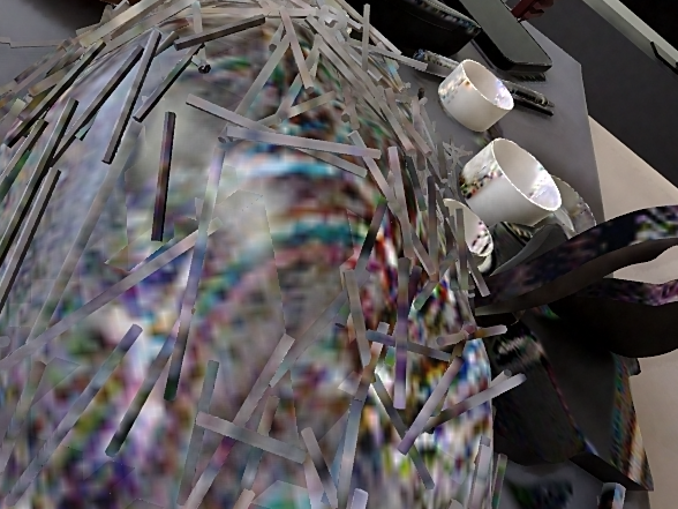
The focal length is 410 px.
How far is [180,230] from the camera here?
2.50 inches

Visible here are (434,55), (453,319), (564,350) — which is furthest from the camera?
(434,55)

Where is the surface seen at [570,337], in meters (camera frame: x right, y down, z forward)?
(0.085, 0.031, 0.175)

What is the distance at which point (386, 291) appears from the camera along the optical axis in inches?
2.96

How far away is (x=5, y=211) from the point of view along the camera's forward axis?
2.75 inches

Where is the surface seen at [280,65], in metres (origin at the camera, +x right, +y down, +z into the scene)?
(-0.013, -0.038, 0.080)

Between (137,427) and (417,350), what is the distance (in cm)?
4.7

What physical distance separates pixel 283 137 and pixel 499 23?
0.340m

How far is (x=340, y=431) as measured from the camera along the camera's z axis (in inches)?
2.46

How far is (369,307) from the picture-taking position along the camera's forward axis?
71 mm

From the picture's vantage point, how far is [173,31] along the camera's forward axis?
2.83 inches

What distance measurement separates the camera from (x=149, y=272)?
0.195 ft

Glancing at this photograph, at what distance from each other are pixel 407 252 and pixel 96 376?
0.055 m

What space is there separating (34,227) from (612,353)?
204 millimetres

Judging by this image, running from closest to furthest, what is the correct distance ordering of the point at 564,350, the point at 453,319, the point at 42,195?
the point at 42,195 < the point at 453,319 < the point at 564,350

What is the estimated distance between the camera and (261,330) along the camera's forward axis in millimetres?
62

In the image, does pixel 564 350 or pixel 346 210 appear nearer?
pixel 346 210

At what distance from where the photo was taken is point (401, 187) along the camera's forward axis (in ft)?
0.252

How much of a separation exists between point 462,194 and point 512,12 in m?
0.077

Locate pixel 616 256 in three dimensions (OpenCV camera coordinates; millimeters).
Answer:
(67, 0, 117)

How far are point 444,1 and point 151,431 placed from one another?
35.8cm

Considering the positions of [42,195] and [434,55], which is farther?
[434,55]

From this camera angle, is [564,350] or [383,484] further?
[564,350]
